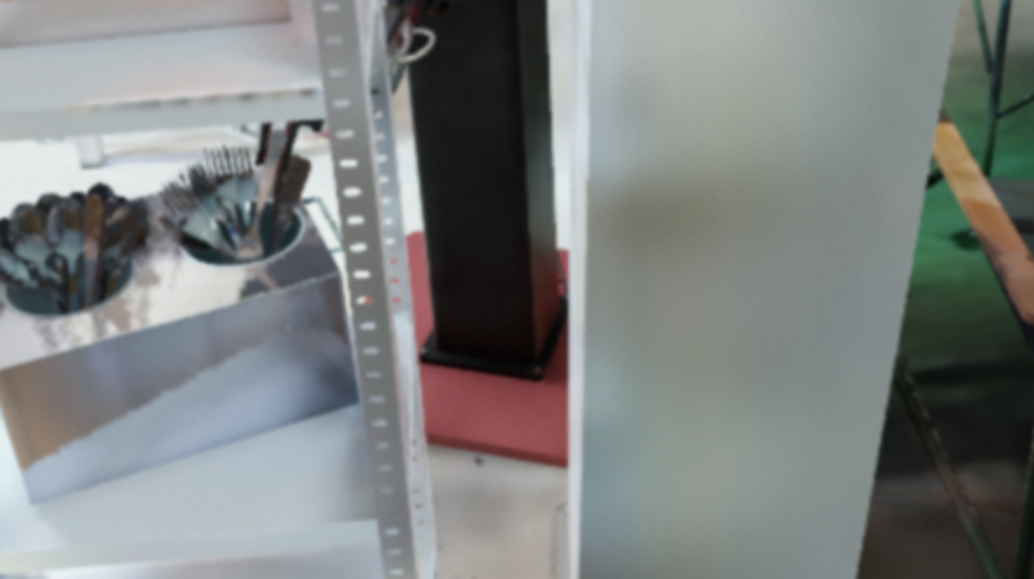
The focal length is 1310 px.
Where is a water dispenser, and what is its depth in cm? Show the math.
Position in the image: (810, 112)
Edges: (570, 239), (915, 241)
Apparent span = √((915 − 570)² + (241 − 239)²) = 345 px
Real span ≈ 30.9 cm
Distance = focal length × real span / apparent span = 1310 × 30.9 / 345 = 117.3 cm
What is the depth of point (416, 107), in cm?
174.3
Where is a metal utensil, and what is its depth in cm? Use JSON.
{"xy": [253, 246], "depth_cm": 122.6}
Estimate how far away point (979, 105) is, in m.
2.671
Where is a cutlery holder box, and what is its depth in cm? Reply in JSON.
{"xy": [135, 411], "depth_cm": 118.0}
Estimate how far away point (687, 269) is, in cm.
117.4
